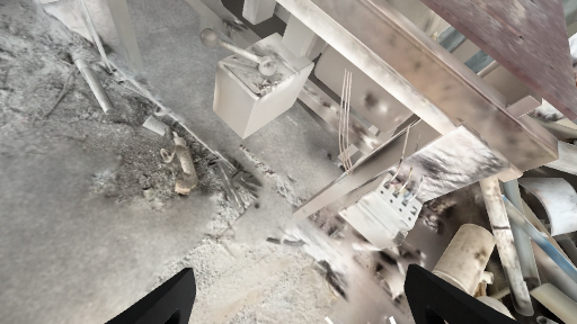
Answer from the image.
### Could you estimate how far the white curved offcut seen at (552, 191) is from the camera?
It's 82.8 cm away.

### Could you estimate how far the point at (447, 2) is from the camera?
It's 23.8 cm away.

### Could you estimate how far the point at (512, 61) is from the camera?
It's 22.4 cm away.

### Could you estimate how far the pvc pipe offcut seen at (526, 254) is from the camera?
It's 76.8 cm away.

